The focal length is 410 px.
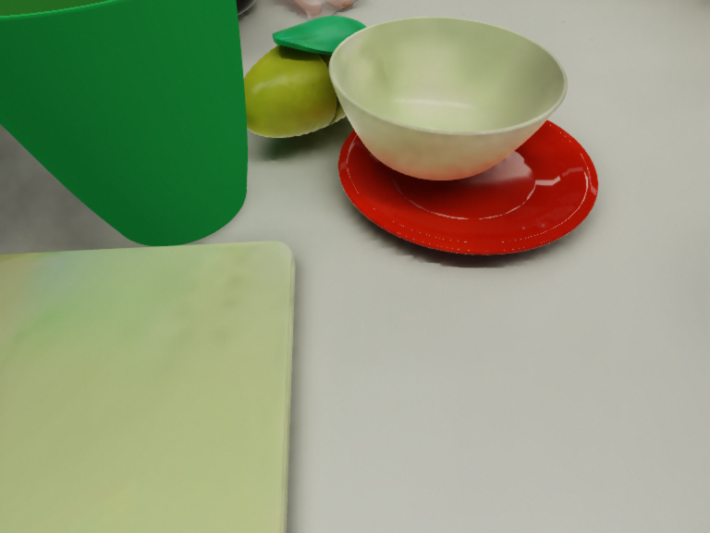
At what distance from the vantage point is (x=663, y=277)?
133 mm

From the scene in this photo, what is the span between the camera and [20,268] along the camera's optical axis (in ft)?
0.423

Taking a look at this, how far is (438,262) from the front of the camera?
14.0cm

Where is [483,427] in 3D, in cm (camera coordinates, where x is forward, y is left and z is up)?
(10.4, -3.3, -4.1)

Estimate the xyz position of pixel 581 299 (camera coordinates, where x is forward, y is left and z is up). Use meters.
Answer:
(0.128, -0.071, -0.010)

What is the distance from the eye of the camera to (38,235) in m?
0.154

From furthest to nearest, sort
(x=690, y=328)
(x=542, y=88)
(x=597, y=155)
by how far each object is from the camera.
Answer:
(x=597, y=155) > (x=542, y=88) > (x=690, y=328)

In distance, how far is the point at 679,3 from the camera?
0.284m

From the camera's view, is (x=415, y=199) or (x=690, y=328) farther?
(x=415, y=199)

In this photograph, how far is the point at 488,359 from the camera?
116 millimetres

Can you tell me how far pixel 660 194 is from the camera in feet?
0.518

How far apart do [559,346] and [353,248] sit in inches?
2.82

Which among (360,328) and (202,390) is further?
(360,328)

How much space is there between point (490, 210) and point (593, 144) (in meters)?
0.071

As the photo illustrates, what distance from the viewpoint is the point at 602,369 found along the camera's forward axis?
11.3 cm

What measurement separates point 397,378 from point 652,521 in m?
0.064

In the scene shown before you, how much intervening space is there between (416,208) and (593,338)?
2.79 inches
